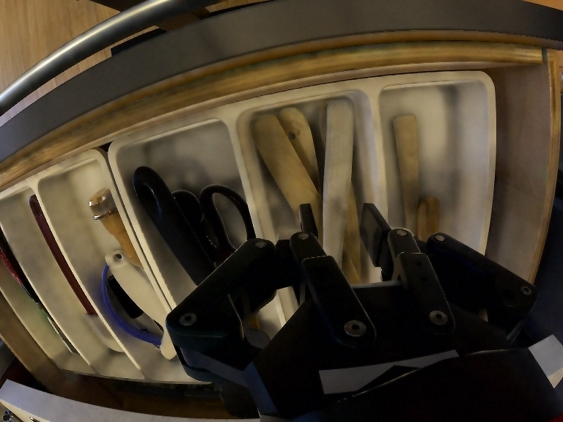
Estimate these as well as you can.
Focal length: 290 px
Of pixel <25, 194> and the wooden utensil at <409, 127>, the one nearer the lens is the wooden utensil at <409, 127>.
Comparing pixel <319, 335> and pixel <70, 324>, the smaller distance from the camera belongs to pixel <319, 335>.
Along the camera's viewing axis, pixel <358, 17> is 92mm out.
Pixel <136, 133> has a depth from the camera of 175mm.
